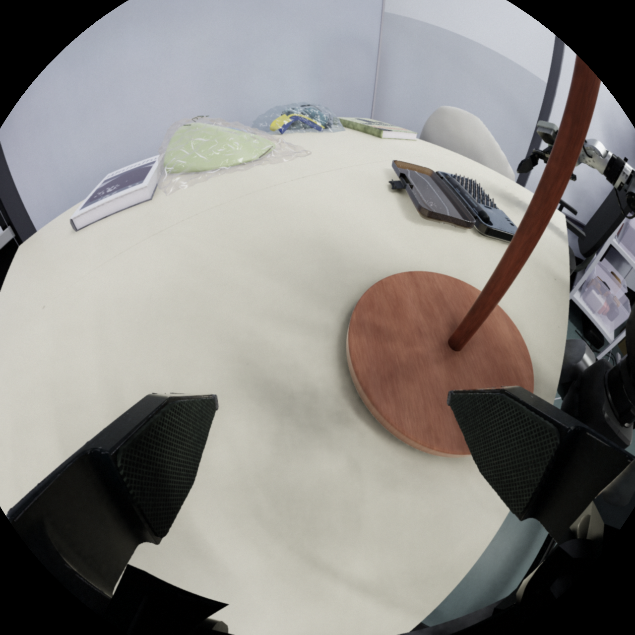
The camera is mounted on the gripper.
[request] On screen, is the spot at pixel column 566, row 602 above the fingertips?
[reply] No.
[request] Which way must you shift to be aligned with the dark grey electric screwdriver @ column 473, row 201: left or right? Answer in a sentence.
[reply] In the photo, the dark grey electric screwdriver @ column 473, row 201 is found to the right of the gripper.
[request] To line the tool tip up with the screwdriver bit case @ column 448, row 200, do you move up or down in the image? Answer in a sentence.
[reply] For the fingers to point right at the screwdriver bit case @ column 448, row 200, the wrist-cam view says move up.
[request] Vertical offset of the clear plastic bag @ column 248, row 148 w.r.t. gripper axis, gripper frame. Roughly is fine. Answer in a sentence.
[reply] To bring the jaws onto the clear plastic bag @ column 248, row 148 vertically in the wrist view, the gripper should travel 28 cm up.
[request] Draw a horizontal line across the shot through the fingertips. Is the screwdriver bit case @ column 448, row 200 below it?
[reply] No.
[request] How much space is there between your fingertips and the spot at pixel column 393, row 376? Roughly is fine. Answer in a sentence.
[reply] Distance from the claw tips to the spot at pixel column 393, row 376 is estimated at 6 cm.
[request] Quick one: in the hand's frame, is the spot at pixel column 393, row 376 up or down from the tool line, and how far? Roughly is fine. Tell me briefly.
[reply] The gripper should go 1 cm down.
